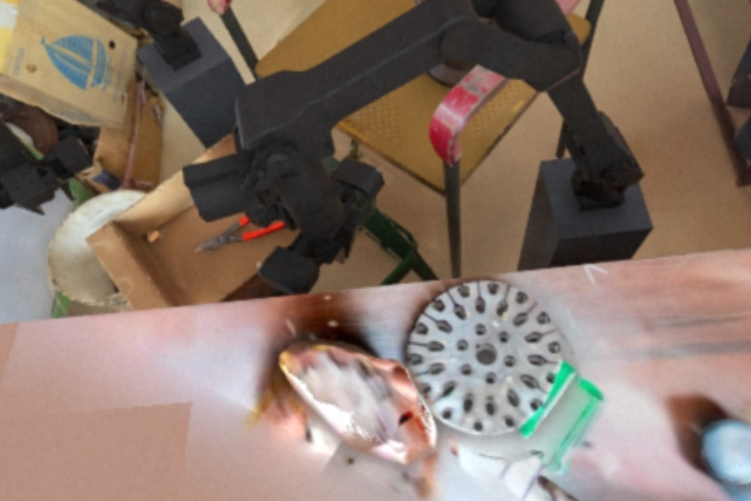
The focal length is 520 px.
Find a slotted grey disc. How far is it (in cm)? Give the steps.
Position in the image: (524, 369)
Opposite edges: (429, 409), (536, 302)
Size in the image = √((536 − 429)² + (409 − 302)²) = 151 px
True size ≈ 12.2 cm
Depth = focal length × true size ÷ size in the image = 520 × 12.2 ÷ 151 = 42.0 cm
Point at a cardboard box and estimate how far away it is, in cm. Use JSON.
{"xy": [80, 68], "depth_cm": 113.1}
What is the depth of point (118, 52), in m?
1.215
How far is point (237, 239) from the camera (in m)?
0.797
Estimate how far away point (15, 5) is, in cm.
99.7
